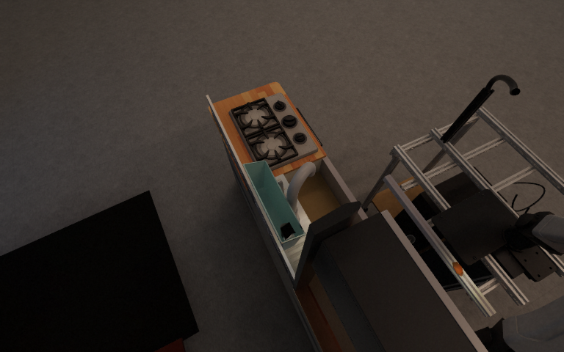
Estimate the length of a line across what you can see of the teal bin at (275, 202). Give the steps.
Real span ~ 22.7 cm
Edge pixels: (254, 162), (295, 244)
Span in the image = sqrt((295 - 254)**2 + (244 - 162)**2) = 92 px
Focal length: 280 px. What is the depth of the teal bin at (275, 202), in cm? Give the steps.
Distance from the camera = focal length * real span / span in the image = 280 * 22.7 / 92 = 69.1 cm
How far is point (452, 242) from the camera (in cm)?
69.3
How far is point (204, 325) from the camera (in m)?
1.144
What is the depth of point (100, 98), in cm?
174.3
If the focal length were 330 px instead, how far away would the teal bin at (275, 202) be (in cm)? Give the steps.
Distance from the camera = focal length * real span / span in the image = 330 * 22.7 / 92 = 81.4 cm
